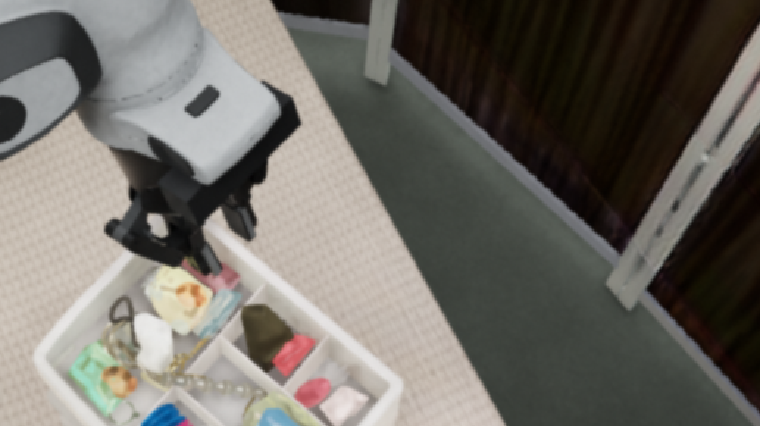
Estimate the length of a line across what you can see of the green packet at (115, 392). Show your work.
True size ≈ 6.2 cm
Endpoints: (80, 354), (138, 416)
Size in the image = √((138 - 80)² + (416 - 354)²) = 85 px
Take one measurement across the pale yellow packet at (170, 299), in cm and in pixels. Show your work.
True size ≈ 3.4 cm
Endpoints: (158, 312), (193, 277)
Size in the image = √((193 - 158)² + (312 - 277)²) = 49 px
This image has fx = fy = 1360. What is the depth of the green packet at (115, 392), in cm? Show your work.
Distance = focal length × true size / size in the image = 1360 × 6.2 / 85 = 99.2 cm
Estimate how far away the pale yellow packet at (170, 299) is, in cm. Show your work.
Distance = focal length × true size / size in the image = 1360 × 3.4 / 49 = 94.4 cm
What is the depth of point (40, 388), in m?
1.142
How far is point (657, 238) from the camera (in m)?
1.739
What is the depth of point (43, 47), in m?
0.682
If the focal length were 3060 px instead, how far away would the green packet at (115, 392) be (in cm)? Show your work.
Distance = focal length × true size / size in the image = 3060 × 6.2 / 85 = 223.2 cm
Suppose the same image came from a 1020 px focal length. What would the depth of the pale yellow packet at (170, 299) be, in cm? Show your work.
Distance = focal length × true size / size in the image = 1020 × 3.4 / 49 = 70.8 cm
